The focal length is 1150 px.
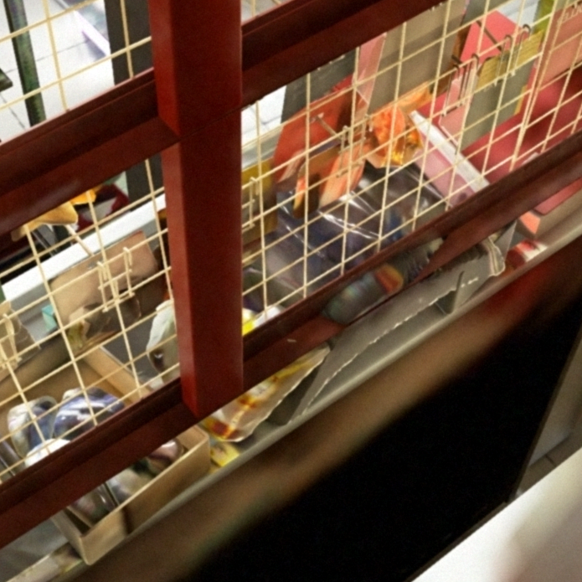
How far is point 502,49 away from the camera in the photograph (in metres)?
0.991

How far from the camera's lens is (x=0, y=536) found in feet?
3.132

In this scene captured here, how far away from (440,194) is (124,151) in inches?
20.90

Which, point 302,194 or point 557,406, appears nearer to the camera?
point 302,194

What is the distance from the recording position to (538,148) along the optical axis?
4.295ft

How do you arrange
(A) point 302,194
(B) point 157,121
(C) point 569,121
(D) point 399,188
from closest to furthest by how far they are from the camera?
(B) point 157,121 → (A) point 302,194 → (D) point 399,188 → (C) point 569,121

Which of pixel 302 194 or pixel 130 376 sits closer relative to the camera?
pixel 302 194

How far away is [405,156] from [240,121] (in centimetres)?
35.3

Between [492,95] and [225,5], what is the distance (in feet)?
1.431

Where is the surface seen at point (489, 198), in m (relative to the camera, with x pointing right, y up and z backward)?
(0.203, 0.094, -1.166)

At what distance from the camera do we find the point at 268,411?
111.2 cm

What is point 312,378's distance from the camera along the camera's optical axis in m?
1.129

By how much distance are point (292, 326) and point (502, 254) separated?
0.309 metres

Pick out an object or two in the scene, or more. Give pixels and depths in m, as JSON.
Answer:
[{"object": "wire rack", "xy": [395, 98], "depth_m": 0.930}]

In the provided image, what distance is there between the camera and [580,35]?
3.531ft

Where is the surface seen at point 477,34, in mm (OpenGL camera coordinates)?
(232, 318, -1408)

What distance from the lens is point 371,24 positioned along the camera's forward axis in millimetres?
794

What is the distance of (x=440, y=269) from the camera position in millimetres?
1148
